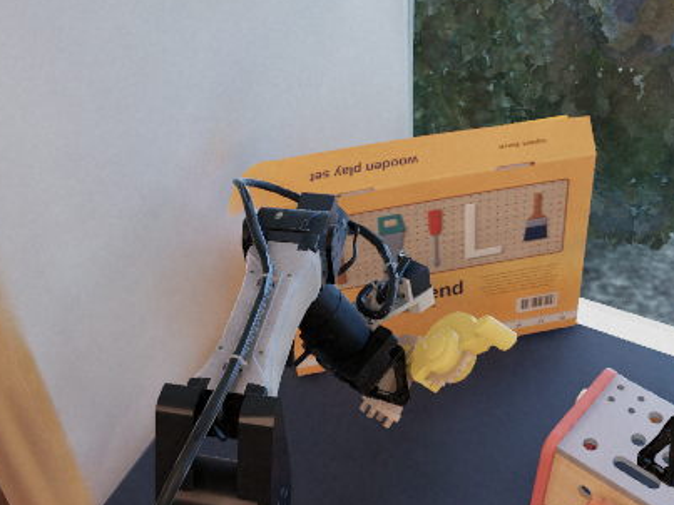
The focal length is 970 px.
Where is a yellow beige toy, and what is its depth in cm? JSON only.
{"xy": [427, 355], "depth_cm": 98.7}
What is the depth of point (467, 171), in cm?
111.8
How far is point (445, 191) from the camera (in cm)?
113.2
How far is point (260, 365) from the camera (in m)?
0.74
